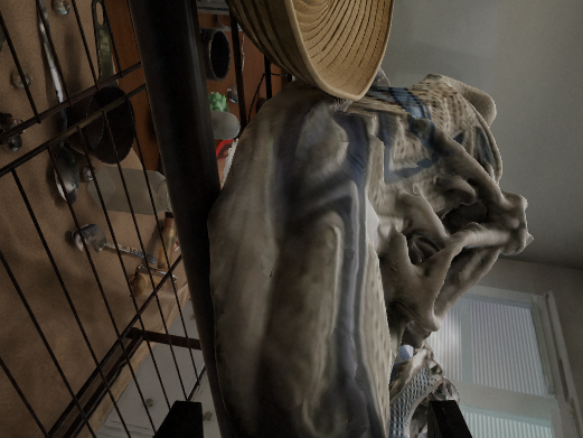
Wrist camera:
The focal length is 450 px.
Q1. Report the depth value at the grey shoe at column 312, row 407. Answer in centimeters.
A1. 10.2

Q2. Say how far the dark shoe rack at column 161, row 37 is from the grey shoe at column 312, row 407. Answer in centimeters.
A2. 8.7

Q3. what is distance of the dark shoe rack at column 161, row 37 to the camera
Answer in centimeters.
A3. 10.0

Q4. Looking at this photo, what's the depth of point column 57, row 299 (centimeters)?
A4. 53.6

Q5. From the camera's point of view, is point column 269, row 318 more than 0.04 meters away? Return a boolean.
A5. true

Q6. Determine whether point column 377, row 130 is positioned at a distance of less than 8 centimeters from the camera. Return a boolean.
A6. false

